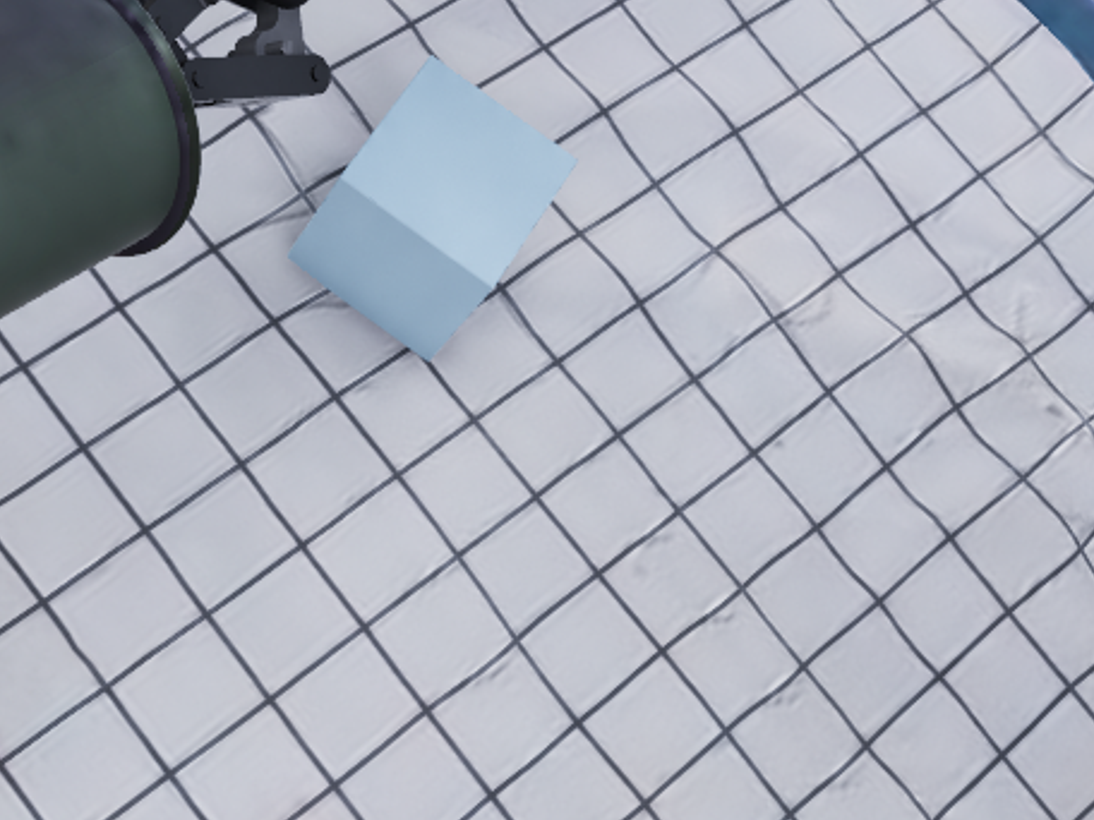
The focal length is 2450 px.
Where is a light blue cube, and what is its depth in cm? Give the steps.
Pixel: (469, 195)
Endpoints: (360, 311), (505, 108)
Apparent size = √((505 − 360)² + (311 − 108)²) = 249 px
True size ≈ 9.8 cm
Depth = focal length × true size / apparent size = 2450 × 9.8 / 249 = 96.4 cm
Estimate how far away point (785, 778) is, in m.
0.937
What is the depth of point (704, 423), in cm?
99.6
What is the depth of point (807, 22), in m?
1.103
